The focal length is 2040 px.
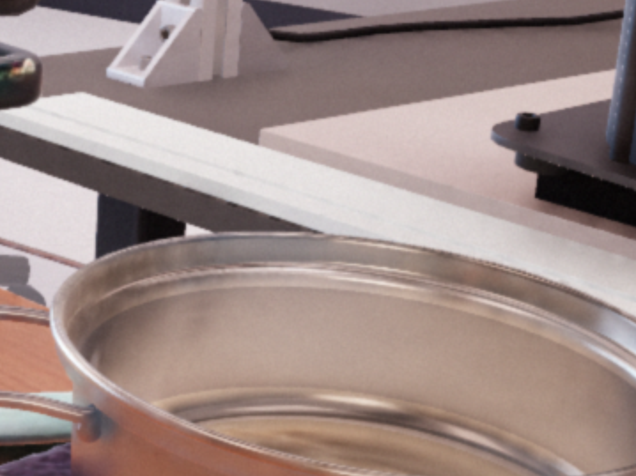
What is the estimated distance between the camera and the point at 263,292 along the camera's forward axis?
0.347 m

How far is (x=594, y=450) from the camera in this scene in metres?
0.333

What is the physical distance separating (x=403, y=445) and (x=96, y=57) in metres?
0.421

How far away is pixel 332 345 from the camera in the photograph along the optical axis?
13.89 inches

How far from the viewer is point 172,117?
662mm

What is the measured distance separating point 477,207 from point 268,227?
0.057 m

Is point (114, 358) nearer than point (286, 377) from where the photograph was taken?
Yes

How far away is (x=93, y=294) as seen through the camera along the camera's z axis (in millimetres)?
320

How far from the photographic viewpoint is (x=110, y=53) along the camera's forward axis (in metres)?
0.752

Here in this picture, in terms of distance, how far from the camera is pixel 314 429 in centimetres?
34.8

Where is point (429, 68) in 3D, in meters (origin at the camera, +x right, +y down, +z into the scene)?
(0.042, -0.064, 0.773)

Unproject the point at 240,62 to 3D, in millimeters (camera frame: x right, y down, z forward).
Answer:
(-28, -63, 732)

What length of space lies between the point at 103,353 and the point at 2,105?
0.192 m

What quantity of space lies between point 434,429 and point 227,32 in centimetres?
38.9

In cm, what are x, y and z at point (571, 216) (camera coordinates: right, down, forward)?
(6.7, -0.6, 54.4)

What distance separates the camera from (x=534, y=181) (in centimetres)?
57.8

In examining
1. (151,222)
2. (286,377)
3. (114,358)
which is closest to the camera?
(114,358)

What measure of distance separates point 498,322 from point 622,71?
0.622 feet

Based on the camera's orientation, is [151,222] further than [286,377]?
Yes

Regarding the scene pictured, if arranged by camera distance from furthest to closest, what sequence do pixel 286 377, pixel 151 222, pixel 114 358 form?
pixel 151 222 → pixel 286 377 → pixel 114 358

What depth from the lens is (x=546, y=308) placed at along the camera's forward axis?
0.343 metres

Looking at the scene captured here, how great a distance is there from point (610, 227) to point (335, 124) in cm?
11.8
